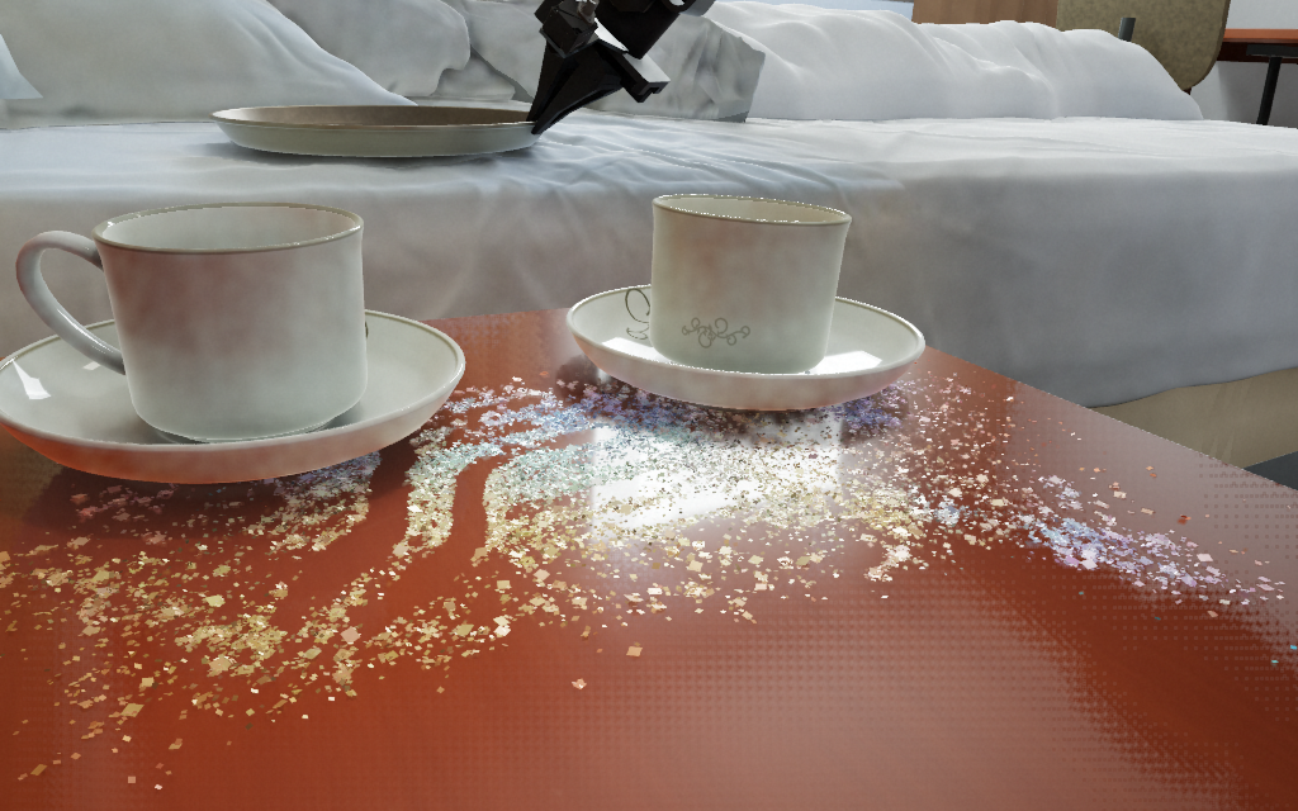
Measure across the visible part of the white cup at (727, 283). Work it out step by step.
Real size: about 6.6 cm
Endpoints: (651, 278), (836, 291)
Apparent size = sqrt((836 - 651)^2 + (291 - 278)^2) = 185 px
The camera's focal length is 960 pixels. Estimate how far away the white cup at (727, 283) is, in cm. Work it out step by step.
Distance = focal length * real size / apparent size = 960 * 6.6 / 185 = 34.2 cm
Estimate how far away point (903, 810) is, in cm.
16.5
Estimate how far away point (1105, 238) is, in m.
0.973
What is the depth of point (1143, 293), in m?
1.032
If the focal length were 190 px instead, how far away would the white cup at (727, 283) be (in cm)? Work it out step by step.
Distance = focal length * real size / apparent size = 190 * 6.6 / 185 = 6.8 cm
